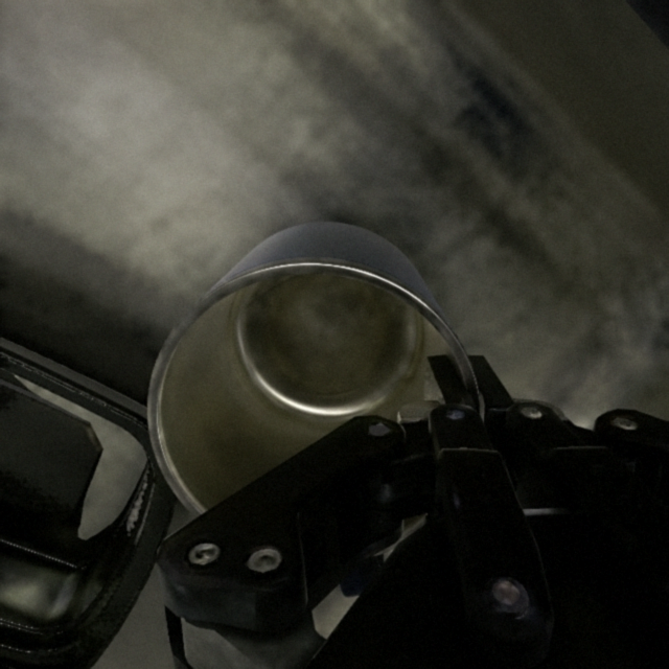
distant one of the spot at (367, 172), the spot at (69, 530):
The spot at (69, 530).
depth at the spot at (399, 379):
0.23 meters.
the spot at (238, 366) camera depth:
0.23 meters.
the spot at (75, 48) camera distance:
0.22 meters.
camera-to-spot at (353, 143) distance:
0.23 meters.
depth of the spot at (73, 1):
0.21 meters.
